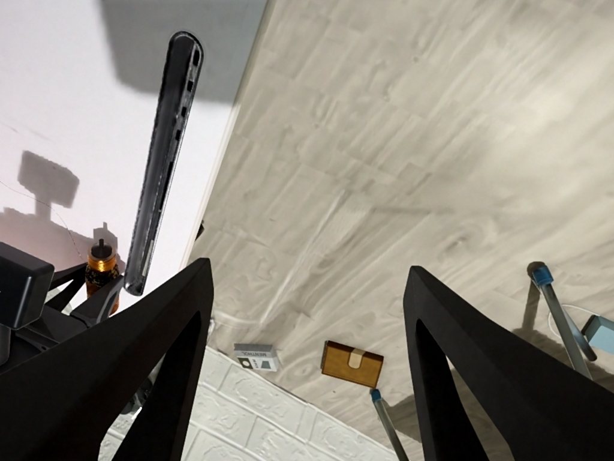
[request] How wide must the gripper open to fit around the cigarette pack at [257, 356]?
[reply] 9.0 cm
